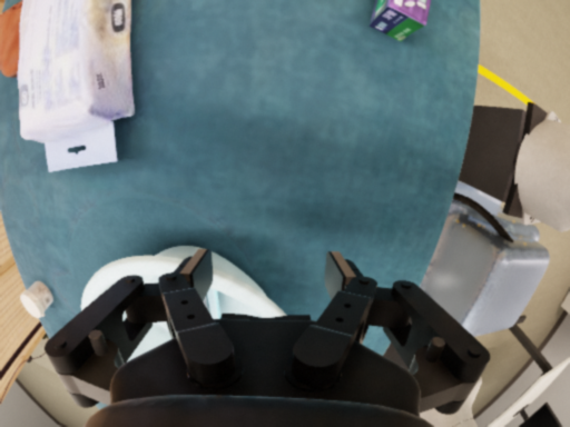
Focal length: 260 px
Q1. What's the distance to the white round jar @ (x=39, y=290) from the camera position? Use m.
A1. About 0.286 m

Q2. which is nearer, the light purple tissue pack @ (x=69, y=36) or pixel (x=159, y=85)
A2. The light purple tissue pack @ (x=69, y=36)

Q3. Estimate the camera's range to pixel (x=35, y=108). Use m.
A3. About 0.146 m

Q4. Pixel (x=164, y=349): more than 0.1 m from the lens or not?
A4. Nope

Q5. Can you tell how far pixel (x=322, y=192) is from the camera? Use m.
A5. About 0.267 m

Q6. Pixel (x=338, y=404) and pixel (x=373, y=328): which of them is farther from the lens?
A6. Pixel (x=373, y=328)

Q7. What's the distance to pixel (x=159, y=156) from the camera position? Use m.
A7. About 0.244 m

